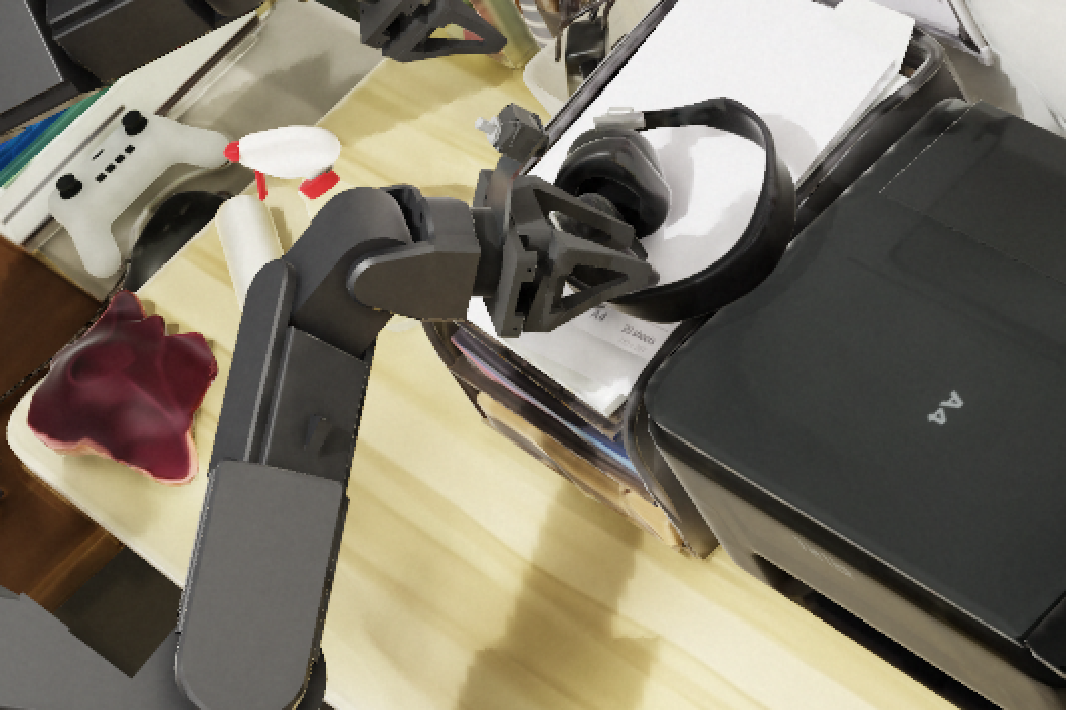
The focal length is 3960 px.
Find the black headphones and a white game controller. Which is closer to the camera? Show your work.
Black headphones: at (614, 175), depth ≈ 263.6 cm
White game controller: at (83, 196), depth ≈ 327.3 cm
Compare the depths: 263.6 < 327.3
Closer to the camera: black headphones
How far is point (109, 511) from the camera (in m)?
3.00
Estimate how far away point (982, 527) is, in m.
2.37
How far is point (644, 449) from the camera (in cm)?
261.7
